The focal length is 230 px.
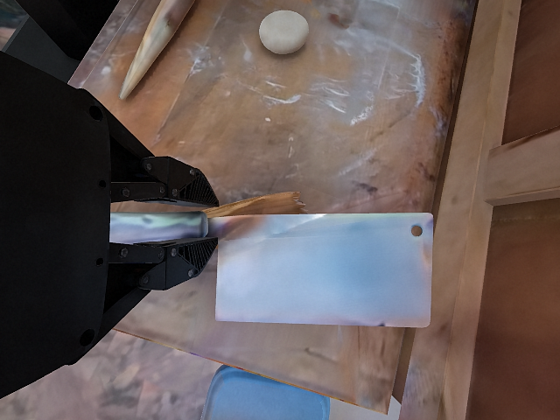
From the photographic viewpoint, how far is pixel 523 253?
20.3cm

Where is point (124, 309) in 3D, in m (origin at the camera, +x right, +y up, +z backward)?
(-0.070, -0.045, -0.103)

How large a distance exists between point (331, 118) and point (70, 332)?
0.35 m

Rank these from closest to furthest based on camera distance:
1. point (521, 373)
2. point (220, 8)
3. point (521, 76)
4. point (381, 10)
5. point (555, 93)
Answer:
point (521, 373) → point (555, 93) → point (521, 76) → point (220, 8) → point (381, 10)

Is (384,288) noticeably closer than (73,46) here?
Yes

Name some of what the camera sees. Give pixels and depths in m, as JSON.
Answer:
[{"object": "rolling pin", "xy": [164, 32], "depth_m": 0.307}, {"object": "metal cleaver", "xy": [377, 276], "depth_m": 0.184}]

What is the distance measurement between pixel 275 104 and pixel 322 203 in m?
0.16

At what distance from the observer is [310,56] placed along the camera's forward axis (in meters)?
0.36

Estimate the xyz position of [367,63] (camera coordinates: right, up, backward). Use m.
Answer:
(0.142, 0.236, -0.368)

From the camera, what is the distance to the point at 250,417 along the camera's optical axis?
0.41 metres

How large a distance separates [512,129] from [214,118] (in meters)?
0.36

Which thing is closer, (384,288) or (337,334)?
(384,288)

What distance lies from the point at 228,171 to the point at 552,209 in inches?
12.84

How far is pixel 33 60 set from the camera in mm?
672

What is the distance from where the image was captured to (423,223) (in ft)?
0.60

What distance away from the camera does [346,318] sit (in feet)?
0.60

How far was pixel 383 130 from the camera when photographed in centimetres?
35.0

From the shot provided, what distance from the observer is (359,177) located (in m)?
0.33
